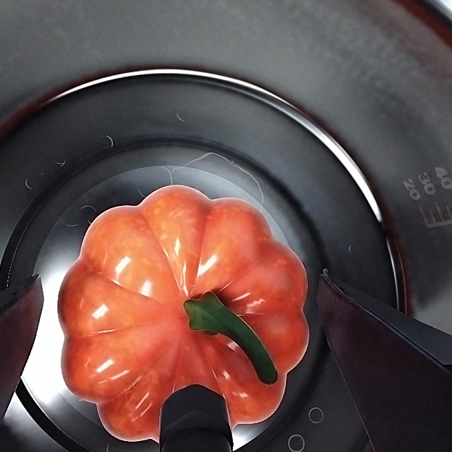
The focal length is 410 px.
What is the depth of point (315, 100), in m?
0.17
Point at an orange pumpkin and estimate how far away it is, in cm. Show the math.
Location: (191, 294)
Endpoints: (58, 320), (303, 305)
Size in pixels = sqrt((303 - 58)**2 + (320 - 305)**2) = 245 px
True size ~ 6.9 cm
Depth = focal length * true size / size in pixels = 410 * 6.9 / 245 = 11.5 cm
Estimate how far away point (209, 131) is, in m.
0.17
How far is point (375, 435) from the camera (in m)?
0.10
